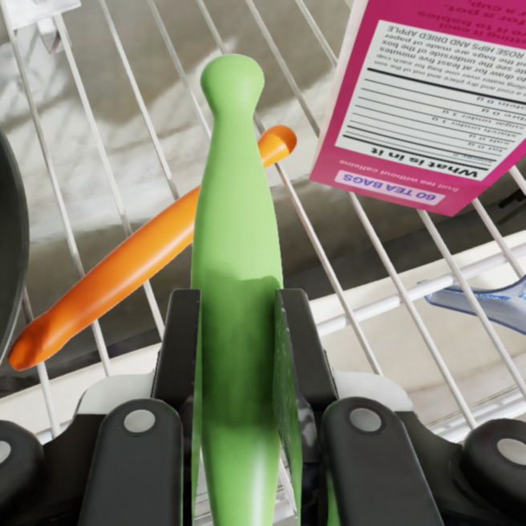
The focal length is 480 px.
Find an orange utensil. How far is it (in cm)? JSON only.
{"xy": [144, 241], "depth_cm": 20.0}
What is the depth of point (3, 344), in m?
0.16
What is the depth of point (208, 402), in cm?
10.6
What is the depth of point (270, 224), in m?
0.12
